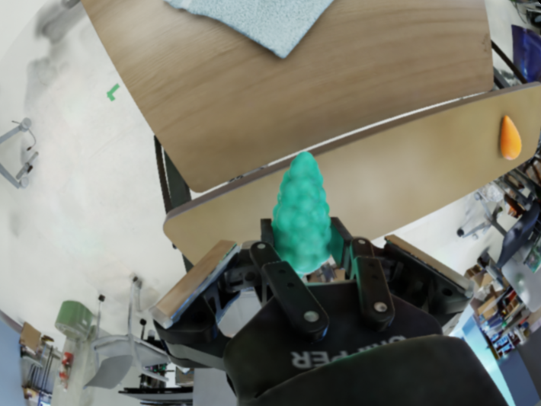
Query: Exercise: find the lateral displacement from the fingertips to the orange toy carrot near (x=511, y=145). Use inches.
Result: right: 12.4 in
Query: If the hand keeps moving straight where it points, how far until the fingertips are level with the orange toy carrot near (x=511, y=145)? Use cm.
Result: 4.9 cm
